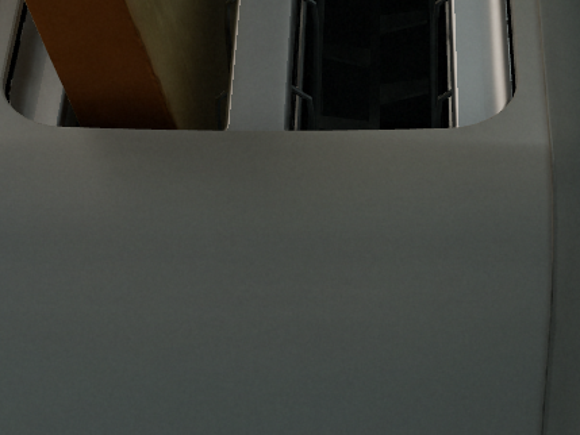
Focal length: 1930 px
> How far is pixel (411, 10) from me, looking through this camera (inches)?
19.5
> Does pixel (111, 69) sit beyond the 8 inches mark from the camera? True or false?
True
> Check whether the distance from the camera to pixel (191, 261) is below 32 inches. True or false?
True
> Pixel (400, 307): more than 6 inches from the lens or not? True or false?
True
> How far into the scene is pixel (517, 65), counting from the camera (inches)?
13.9
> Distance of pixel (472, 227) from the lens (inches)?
13.1
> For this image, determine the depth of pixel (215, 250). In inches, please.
13.1
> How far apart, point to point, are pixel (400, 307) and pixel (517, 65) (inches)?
2.1
